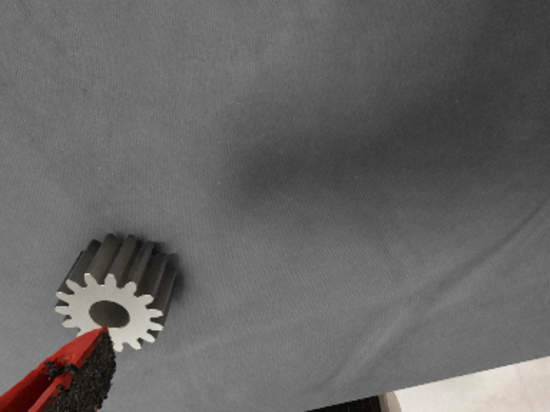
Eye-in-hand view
Input: How should the TCP move, along its own three axes, to reach point column 43, row 120? Use a full sentence.
Output: The fingertips will meet point column 43, row 120 after a gripper-frame move of 94 mm left, 36 mm up and 78 mm forward.
Input: Forward gap along the gripper's axis between gripper tips and the gear @ column 113, row 278? Use a full sentence.
Output: The fingertips would come level with the gear @ column 113, row 278 after a forward move of 61 mm.
Input: The gripper must shift which way to line up with the gear @ column 113, row 278, left or right? Use a full sentence.
Output: To center on the gear @ column 113, row 278, the arm must translate left.
Input: Does point column 400, row 312 appear on the left or right relative to the tool tip? Use a full sentence.
Output: In this image, point column 400, row 312 sits on the gripper's right.
